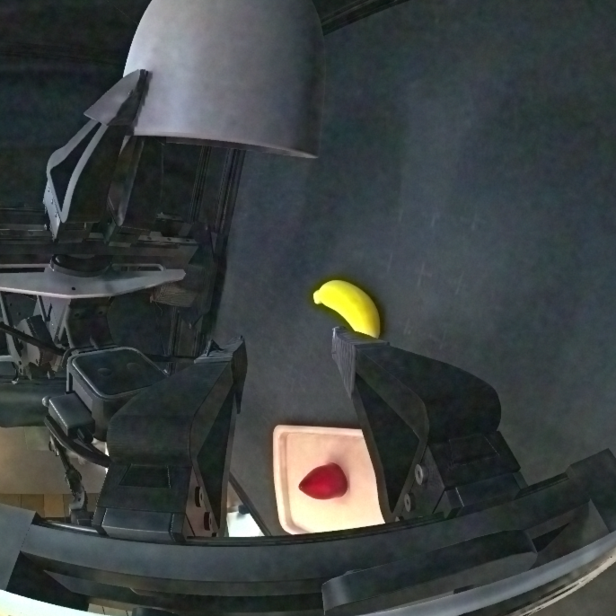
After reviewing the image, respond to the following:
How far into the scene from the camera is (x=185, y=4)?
0.394 ft

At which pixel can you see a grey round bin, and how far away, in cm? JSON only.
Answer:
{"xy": [244, 71], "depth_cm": 13.5}

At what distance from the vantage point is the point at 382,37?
13.24 inches

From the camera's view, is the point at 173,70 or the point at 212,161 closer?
the point at 173,70

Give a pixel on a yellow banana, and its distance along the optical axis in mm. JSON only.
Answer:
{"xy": [345, 304], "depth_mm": 338}

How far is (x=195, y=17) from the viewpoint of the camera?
12.1 cm

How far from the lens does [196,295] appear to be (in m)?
0.65

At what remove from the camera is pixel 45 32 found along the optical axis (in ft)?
1.41

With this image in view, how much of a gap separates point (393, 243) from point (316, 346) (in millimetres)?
152

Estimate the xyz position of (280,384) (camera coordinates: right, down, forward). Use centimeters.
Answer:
(-3.5, 10.2, 47.5)

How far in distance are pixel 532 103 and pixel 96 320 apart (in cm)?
34.5

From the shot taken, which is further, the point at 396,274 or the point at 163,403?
the point at 396,274

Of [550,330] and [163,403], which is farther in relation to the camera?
[550,330]

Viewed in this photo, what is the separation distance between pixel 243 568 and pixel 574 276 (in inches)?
9.89

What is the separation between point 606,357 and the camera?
17.9 centimetres

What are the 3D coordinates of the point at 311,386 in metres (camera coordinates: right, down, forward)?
(0.005, 0.092, 0.423)

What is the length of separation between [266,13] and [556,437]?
0.30m

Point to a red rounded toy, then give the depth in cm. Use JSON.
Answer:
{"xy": [334, 479], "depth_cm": 34.9}

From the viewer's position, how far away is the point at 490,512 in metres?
0.06

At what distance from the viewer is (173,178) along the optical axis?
767mm
